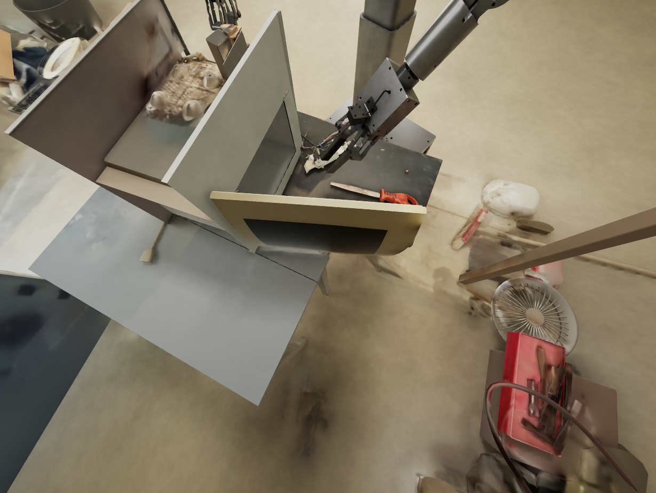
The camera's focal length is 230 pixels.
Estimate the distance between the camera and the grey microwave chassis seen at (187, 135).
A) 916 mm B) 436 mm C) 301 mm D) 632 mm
B

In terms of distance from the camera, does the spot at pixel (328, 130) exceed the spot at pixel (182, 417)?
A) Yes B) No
B

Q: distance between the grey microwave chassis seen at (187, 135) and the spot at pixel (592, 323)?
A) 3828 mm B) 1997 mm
B

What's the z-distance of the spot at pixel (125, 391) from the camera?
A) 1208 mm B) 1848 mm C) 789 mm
A

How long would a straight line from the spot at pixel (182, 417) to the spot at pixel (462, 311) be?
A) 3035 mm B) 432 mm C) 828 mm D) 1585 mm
D

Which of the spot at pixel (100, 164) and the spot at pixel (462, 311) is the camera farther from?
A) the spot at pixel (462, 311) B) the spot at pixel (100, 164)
A

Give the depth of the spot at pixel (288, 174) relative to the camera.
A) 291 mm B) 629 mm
B

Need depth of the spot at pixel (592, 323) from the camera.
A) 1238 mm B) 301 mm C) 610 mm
A

